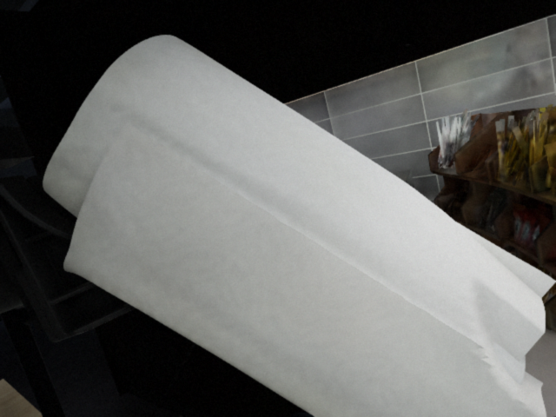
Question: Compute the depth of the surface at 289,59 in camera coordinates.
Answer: ~1.392 m

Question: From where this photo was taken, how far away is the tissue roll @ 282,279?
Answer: ~0.210 m

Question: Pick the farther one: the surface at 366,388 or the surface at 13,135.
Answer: The surface at 13,135

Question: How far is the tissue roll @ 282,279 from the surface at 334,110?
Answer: ~1.606 m

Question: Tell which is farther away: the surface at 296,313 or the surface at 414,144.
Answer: The surface at 414,144

